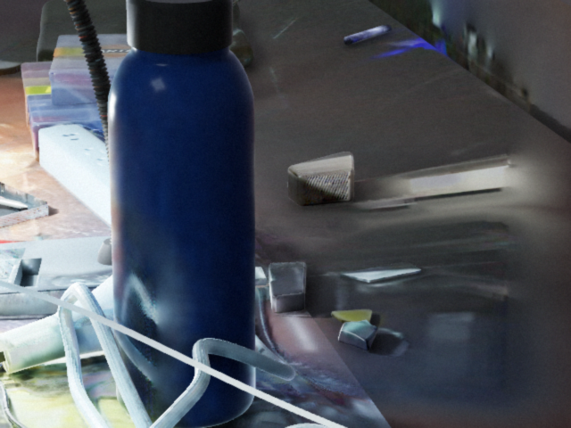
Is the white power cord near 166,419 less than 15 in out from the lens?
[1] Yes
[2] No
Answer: 2
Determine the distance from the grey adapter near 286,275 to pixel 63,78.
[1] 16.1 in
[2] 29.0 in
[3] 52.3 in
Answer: 1
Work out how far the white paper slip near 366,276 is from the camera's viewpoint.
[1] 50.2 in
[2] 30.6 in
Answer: 1
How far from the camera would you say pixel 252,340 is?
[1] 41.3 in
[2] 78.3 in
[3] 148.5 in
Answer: 1
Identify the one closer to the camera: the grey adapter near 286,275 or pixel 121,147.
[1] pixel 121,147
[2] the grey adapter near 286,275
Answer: 1
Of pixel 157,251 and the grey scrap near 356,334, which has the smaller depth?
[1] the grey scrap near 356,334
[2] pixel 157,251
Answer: 2
